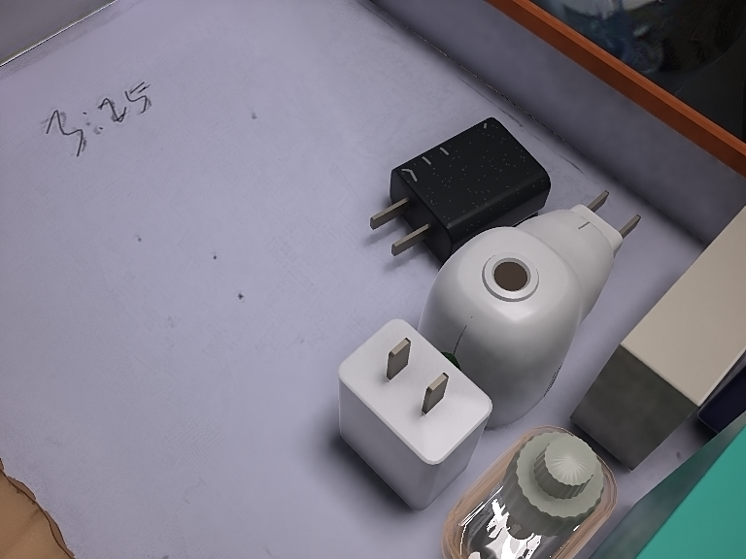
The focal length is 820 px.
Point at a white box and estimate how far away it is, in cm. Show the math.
Pixel: (714, 292)
Opposite edges: (652, 307), (725, 374)
Apparent size = √((725 - 652)² + (374 - 307)²) = 99 px
Physical size ≈ 2.3 cm
Depth = focal length × physical size / apparent size = 820 × 2.3 / 99 = 19.1 cm
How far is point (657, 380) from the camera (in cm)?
20.1
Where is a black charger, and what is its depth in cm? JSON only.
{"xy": [507, 177], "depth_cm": 26.8}
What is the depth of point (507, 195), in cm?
26.5
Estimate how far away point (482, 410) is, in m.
0.20
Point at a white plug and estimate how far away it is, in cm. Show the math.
Pixel: (494, 332)
Opposite edges: (449, 257), (579, 326)
Apparent size = √((579 - 449)² + (326 - 257)²) = 147 px
Physical size ≈ 3.9 cm
Depth = focal length × physical size / apparent size = 820 × 3.9 / 147 = 21.8 cm
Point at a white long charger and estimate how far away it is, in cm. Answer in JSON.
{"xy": [443, 428], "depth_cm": 19.8}
